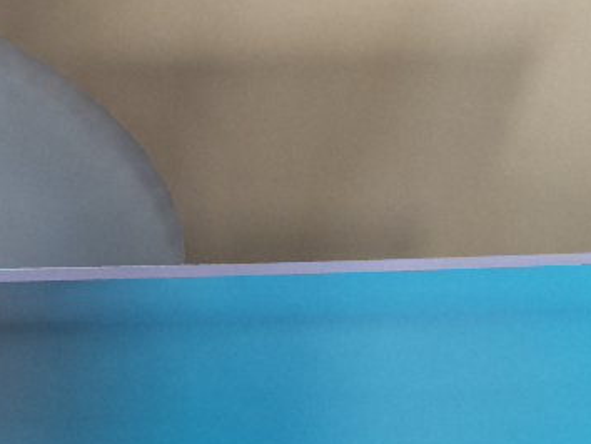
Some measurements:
camera distance the spot at pixel (x=30, y=132) minus the spot at pixel (x=284, y=309):
2.6cm
depth at the spot at pixel (x=147, y=344):
5.6cm
sensor-to-spot at pixel (x=45, y=136) distance:
8.2cm
